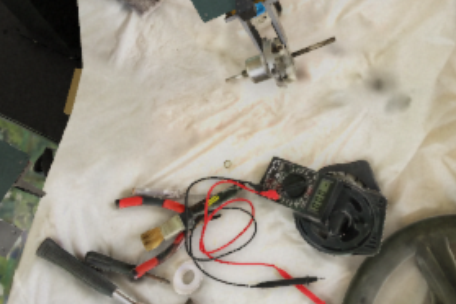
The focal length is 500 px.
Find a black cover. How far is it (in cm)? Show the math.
Position in the image: (353, 208)
Endpoints: (326, 253), (358, 186)
Apparent span = √((358 − 326)² + (253 − 186)²) = 74 px
True span ≈ 11.2 cm
Depth = focal length × true span / apparent span = 500 × 11.2 / 74 = 75.7 cm
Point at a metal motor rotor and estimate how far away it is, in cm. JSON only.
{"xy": [286, 62], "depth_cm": 79.4}
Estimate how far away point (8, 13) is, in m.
1.210
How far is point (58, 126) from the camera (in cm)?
113.0
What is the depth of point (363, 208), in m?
0.760
